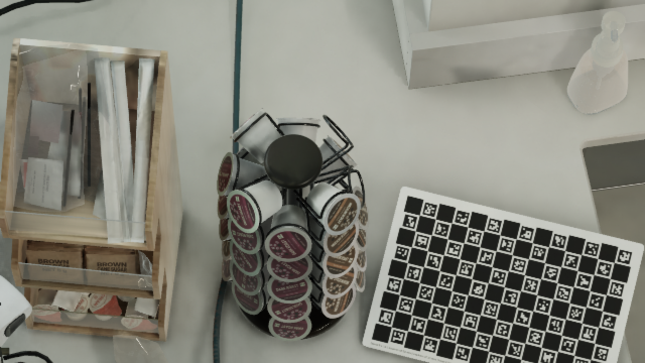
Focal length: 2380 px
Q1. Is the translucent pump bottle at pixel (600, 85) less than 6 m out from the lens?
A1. Yep.

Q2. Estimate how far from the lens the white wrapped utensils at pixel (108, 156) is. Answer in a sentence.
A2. It's roughly 2.60 m from the lens.

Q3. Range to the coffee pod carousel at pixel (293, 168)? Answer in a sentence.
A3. Its depth is about 2.58 m.

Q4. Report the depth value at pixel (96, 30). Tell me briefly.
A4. Depth: 3.04 m.

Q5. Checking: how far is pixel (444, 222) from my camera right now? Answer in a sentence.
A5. I'd say 2.87 m.

